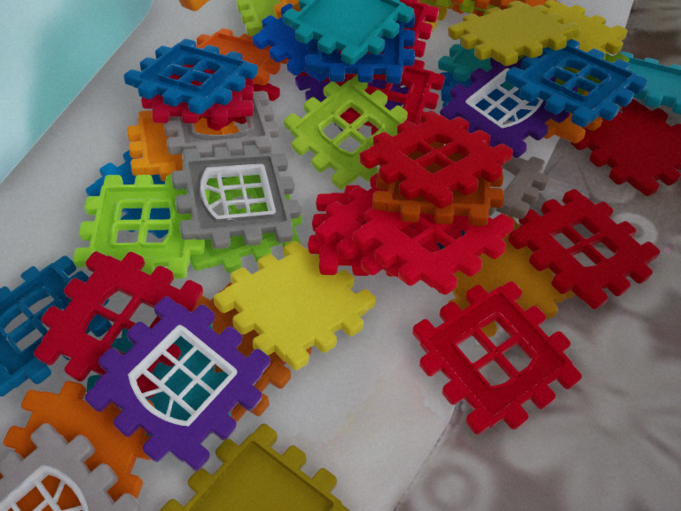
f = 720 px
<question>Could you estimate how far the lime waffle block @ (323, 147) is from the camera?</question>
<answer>36.1 cm</answer>
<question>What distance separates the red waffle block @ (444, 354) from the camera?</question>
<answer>28.7 cm</answer>
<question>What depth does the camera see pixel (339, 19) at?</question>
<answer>37.4 cm</answer>
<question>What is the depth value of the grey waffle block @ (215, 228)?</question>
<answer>31.6 cm</answer>
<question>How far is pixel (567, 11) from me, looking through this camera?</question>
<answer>40.5 cm</answer>
